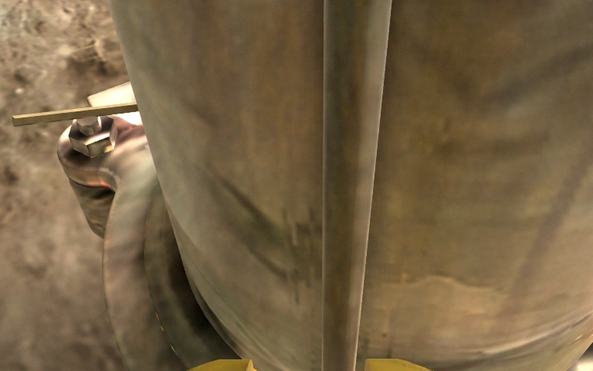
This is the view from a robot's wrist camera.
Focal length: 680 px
Question: How far apart are pixel x=159, y=147 and pixel x=106, y=239 in real space, point to point, in centimetres?
Answer: 7.2

Question: Could you estimate how far pixel x=341, y=299 is from the camera, in centimetres?
Answer: 8.7

Question: how much behind pixel x=159, y=147 is pixel x=215, y=330
In centimetres, please.
Answer: 4.3

Question: Does pixel x=106, y=239 appear closer to the camera than pixel x=312, y=140 in this picture? True or false?
Answer: false

